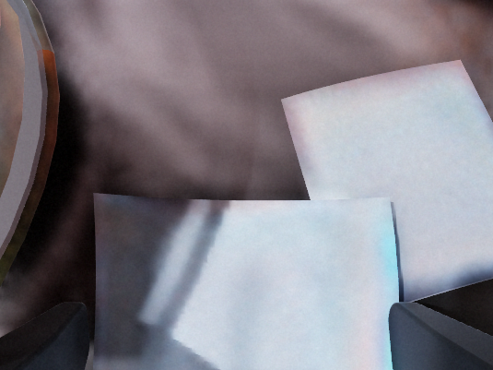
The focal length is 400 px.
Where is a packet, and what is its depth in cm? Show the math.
Pixel: (393, 137)
Edges: (390, 71), (452, 289)
Size in the image = √((452 − 390)² + (289 − 71)²) = 227 px
Actual size ≈ 4.9 cm
Distance = focal length × actual size ÷ size in the image = 400 × 4.9 ÷ 227 = 8.6 cm
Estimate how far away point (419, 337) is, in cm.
6.3
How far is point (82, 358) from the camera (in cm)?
7.1
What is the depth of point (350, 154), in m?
0.086
